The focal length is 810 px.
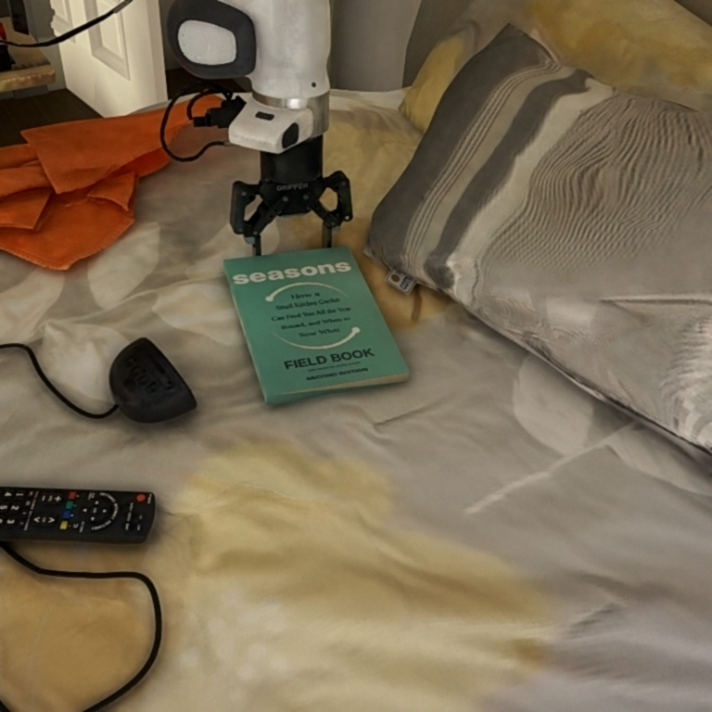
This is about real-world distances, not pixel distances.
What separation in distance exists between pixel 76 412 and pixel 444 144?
20.85 inches

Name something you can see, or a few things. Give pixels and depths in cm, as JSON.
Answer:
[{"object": "black remote control", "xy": [21, 507], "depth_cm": 73.2}, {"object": "black cord", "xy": [154, 649], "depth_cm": 65.1}, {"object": "black corded electronic gadget", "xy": [131, 372], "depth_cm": 83.6}, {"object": "teal book", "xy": [312, 309], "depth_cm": 95.2}]

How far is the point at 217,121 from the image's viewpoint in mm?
976

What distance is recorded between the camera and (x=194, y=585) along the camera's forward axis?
2.335ft

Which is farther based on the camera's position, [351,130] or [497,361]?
[351,130]

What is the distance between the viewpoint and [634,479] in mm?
815

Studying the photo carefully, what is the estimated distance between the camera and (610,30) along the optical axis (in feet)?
3.587

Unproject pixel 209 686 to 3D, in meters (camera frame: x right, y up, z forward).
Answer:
(-0.119, -0.267, 0.653)

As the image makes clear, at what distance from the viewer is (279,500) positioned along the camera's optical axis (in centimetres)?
77.5

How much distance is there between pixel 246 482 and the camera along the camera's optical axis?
787mm

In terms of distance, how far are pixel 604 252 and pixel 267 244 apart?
0.445 m

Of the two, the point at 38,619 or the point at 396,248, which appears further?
the point at 396,248

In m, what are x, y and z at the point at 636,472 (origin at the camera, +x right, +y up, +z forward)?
(0.285, -0.118, 0.821)

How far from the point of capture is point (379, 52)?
2.125 metres

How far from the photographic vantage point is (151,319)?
3.063ft

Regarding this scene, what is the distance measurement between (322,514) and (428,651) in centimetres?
16.2

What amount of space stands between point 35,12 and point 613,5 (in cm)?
205.8
